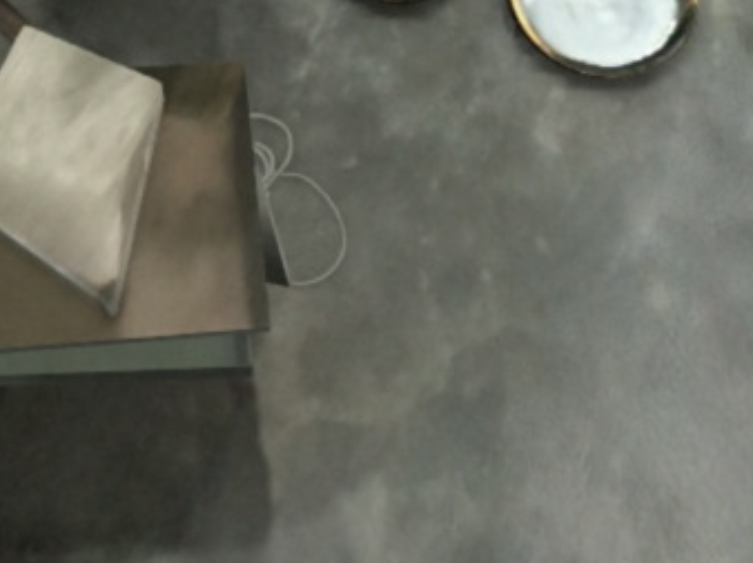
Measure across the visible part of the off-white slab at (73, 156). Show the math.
True size ~ 27.8 cm
Edge pixels: (24, 255), (120, 64)
Size in pixels = sqrt((120 - 24)**2 + (255 - 64)**2) = 214 px
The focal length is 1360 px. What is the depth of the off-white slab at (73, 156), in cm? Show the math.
Distance = focal length * true size / size in pixels = 1360 * 27.8 / 214 = 176.7 cm
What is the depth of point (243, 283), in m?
1.773
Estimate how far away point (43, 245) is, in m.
1.696
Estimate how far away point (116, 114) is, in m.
1.739
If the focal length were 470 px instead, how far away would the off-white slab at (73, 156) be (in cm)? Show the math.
Distance = focal length * true size / size in pixels = 470 * 27.8 / 214 = 61.1 cm
